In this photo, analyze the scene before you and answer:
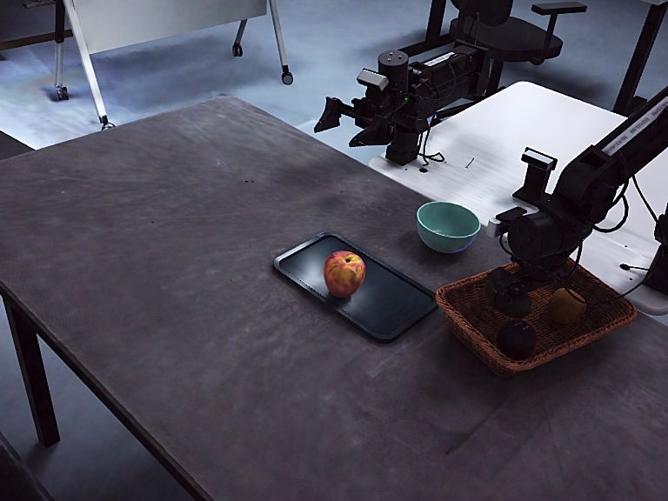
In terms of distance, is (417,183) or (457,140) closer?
(417,183)

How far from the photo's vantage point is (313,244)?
1.25 meters

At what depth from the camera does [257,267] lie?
3.889ft

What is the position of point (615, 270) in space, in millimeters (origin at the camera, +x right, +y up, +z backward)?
(532, -37, -1276)

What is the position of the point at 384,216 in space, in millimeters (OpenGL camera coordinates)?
(101, 69, -1358)

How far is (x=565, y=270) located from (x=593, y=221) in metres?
0.29

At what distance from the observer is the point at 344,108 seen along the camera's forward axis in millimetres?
1395

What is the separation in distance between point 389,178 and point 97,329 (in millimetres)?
717

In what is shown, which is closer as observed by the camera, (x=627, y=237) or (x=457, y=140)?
(x=627, y=237)

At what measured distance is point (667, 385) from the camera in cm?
104.6

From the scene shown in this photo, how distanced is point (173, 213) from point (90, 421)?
80.3 centimetres

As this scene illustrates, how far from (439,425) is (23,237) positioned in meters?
0.79

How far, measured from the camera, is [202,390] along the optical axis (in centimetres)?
94.9

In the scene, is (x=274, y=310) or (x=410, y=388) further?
(x=274, y=310)

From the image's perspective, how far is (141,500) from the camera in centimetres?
162.6

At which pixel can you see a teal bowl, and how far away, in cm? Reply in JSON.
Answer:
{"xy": [461, 225], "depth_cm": 131.0}

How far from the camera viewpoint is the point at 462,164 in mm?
1555

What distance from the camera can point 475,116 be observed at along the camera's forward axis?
5.750ft
